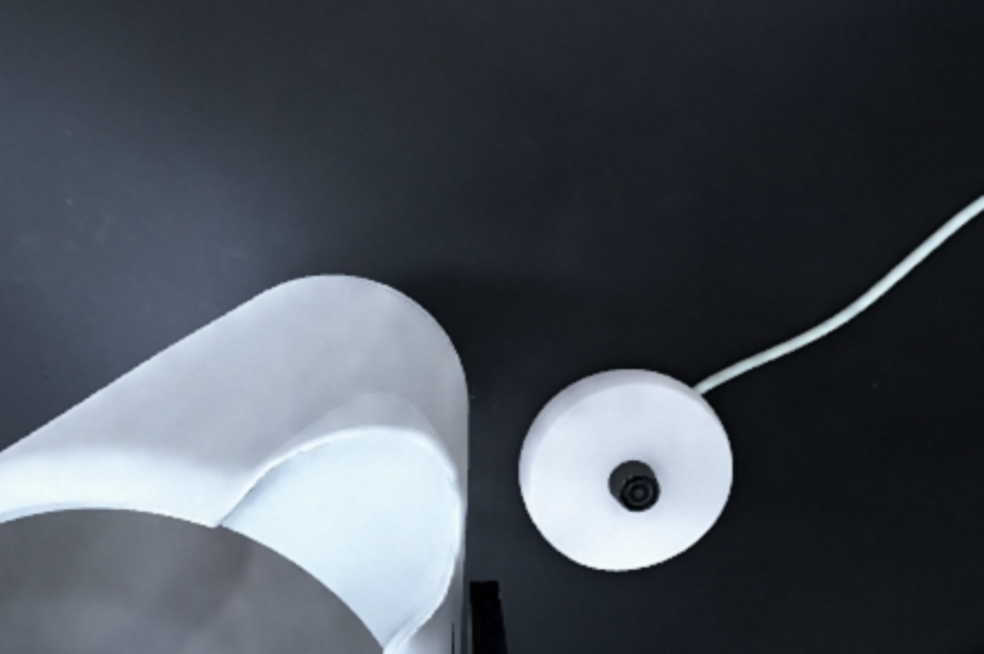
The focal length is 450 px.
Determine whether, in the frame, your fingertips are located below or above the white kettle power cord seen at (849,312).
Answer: Below
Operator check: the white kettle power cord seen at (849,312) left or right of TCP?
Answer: Right
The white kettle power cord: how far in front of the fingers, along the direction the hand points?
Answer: Around 17.2 cm
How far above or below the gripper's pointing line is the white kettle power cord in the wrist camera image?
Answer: Up 3.6 cm
